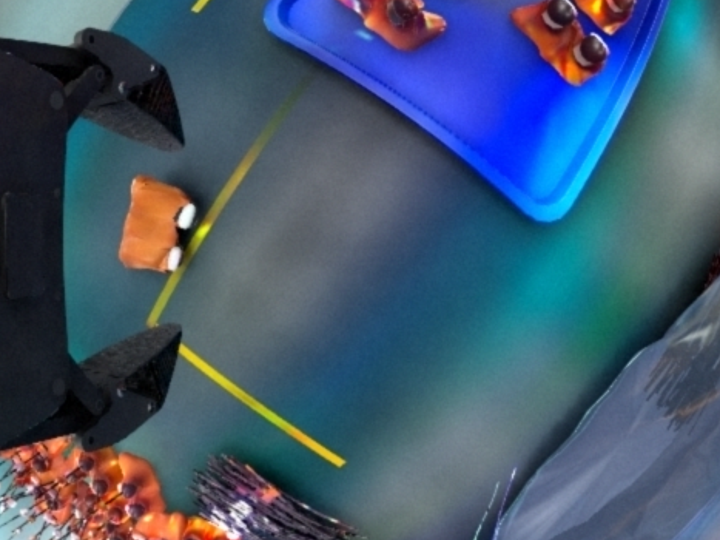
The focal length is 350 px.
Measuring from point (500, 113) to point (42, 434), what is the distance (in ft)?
0.934

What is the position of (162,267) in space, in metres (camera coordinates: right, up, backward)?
(-0.139, 0.002, -0.221)

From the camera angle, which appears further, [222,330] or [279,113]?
[222,330]

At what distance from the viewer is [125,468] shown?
0.827ft

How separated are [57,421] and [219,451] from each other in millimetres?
229

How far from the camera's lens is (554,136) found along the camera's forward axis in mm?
214

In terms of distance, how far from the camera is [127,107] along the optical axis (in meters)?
0.098

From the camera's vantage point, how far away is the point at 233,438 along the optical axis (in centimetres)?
26.1

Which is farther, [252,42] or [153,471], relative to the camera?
[153,471]

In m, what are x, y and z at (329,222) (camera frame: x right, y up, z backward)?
(-0.020, 0.031, -0.230)

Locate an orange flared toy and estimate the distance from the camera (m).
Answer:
(145, 243), 0.208 m

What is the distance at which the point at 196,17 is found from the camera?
204 mm

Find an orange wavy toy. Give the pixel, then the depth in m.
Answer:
[144, 475], 0.258 m

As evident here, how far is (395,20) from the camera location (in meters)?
0.177

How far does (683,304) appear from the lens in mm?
234

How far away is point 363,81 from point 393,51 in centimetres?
3.7

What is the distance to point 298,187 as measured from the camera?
226mm

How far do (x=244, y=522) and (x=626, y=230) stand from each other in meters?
0.408

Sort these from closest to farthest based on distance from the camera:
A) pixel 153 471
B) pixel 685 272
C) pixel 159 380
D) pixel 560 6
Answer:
pixel 159 380
pixel 560 6
pixel 685 272
pixel 153 471
